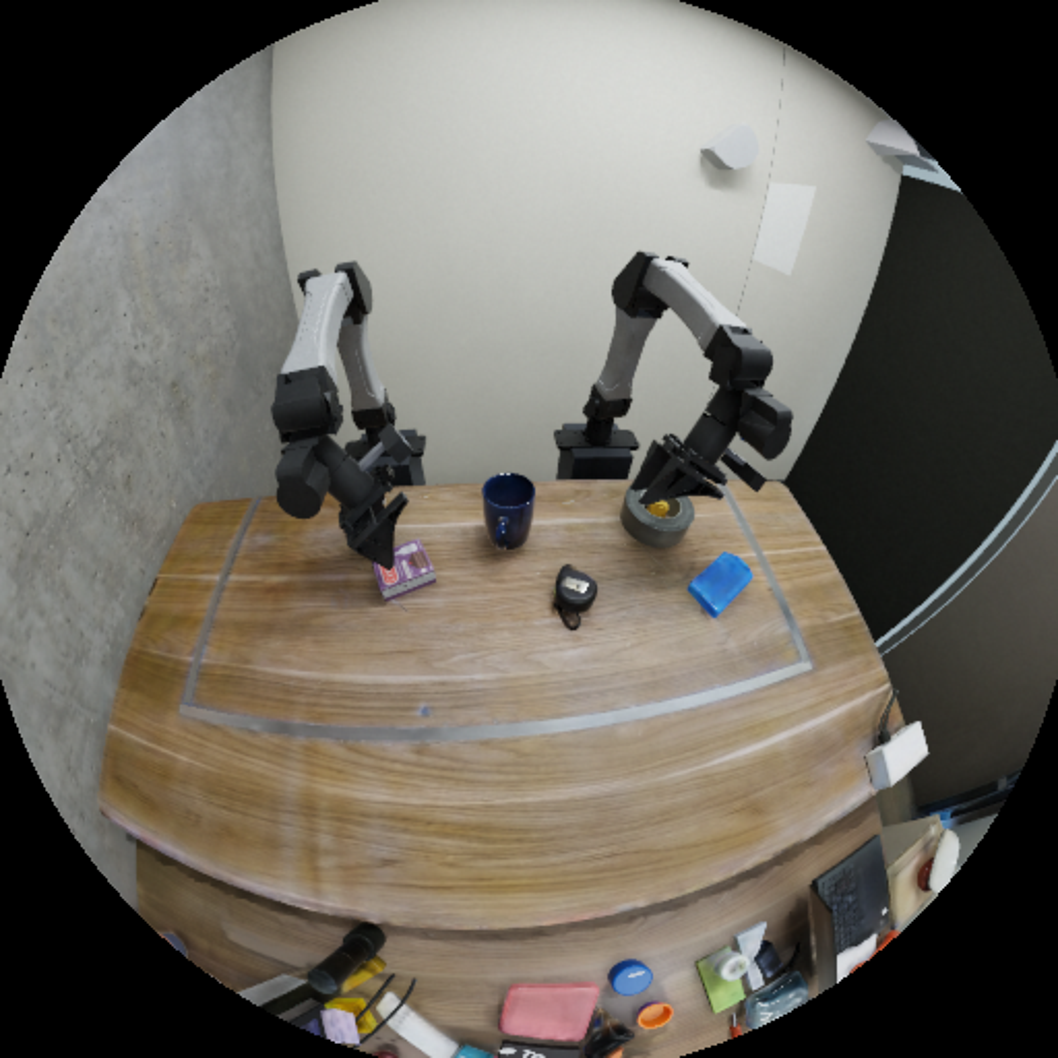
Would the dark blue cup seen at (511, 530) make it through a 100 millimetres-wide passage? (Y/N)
Y
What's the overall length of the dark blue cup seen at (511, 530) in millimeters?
~122 millimetres
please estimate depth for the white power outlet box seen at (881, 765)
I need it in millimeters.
~325 millimetres
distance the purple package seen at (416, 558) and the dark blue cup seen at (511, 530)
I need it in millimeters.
~155 millimetres
